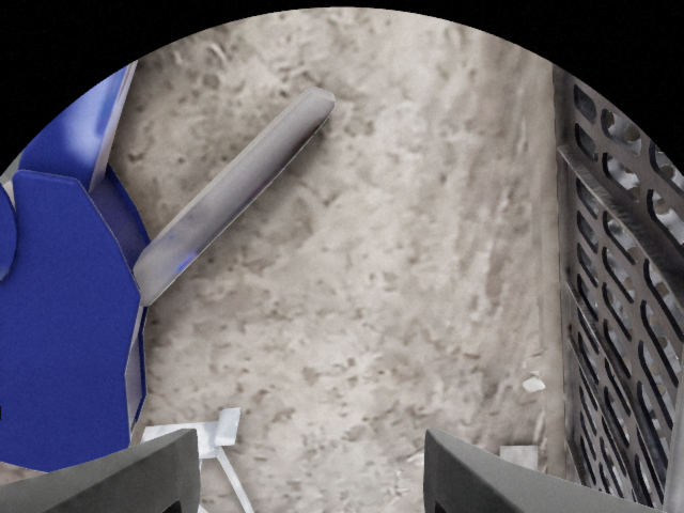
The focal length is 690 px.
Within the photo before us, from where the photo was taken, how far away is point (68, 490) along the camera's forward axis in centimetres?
7.7

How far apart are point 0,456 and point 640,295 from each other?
28.1 cm

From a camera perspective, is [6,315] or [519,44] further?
[6,315]

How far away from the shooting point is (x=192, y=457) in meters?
0.123

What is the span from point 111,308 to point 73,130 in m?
0.074

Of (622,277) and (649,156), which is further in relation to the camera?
(622,277)

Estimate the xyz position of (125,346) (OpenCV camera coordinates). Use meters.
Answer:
(-0.093, 0.039, 0.296)

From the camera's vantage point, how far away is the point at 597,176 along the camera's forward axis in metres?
0.259

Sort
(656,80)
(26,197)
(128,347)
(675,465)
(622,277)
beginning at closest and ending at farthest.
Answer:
(656,80), (675,465), (26,197), (128,347), (622,277)

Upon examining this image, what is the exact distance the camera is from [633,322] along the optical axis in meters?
0.239

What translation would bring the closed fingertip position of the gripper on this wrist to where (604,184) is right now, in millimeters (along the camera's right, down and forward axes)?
(101, -64, 123)

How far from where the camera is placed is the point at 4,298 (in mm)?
285

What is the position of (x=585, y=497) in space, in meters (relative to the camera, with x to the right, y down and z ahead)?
(0.026, 0.026, 0.074)

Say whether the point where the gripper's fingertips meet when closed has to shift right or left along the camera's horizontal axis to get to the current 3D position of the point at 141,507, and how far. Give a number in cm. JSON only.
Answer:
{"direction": "left", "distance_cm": 2.2}

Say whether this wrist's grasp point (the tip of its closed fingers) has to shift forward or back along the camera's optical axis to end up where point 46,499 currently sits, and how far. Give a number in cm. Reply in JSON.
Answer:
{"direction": "back", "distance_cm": 5.6}

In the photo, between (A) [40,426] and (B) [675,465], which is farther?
(A) [40,426]

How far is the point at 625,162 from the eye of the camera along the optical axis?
22.6 centimetres

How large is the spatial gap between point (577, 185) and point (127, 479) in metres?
0.246

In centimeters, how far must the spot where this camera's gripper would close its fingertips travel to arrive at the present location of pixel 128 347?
18.9

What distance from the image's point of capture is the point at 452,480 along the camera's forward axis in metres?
0.099

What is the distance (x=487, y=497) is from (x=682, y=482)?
5.59 inches

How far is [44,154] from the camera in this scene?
0.269 meters

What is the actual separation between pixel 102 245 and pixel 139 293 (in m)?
0.026

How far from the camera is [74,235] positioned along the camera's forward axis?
0.275 meters

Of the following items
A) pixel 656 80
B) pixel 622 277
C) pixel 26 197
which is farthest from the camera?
pixel 622 277

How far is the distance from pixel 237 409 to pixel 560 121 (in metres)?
0.215

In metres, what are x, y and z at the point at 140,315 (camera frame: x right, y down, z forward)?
(-0.095, 0.028, 0.327)
